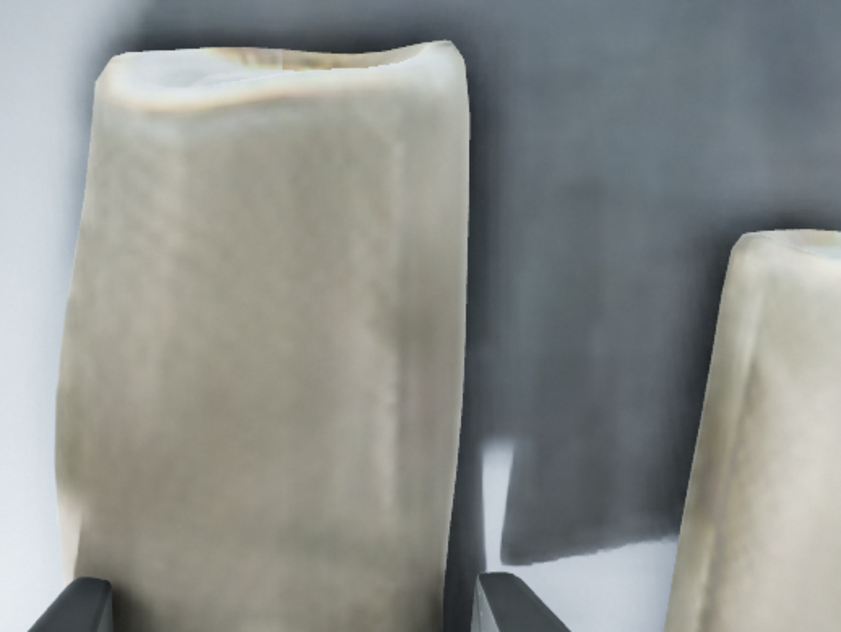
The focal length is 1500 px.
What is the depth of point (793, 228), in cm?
12.0
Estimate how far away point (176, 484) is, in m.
0.107
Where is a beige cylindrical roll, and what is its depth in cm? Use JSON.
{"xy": [306, 590], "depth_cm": 10.9}
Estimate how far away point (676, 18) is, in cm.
11.5
